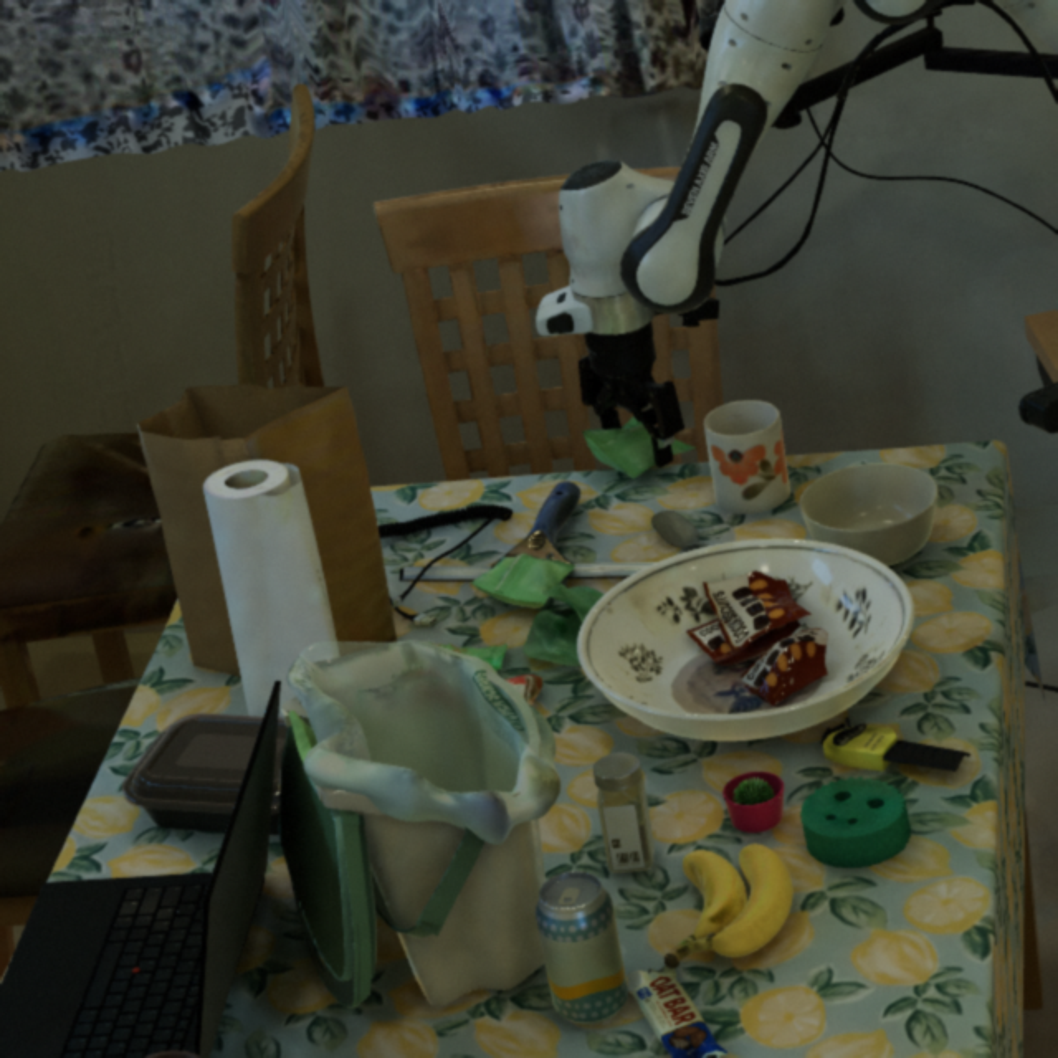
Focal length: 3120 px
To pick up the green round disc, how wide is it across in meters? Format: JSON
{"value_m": 0.09}
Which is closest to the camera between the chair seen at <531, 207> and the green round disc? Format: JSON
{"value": "green round disc"}
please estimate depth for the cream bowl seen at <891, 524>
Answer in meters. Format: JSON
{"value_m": 3.31}
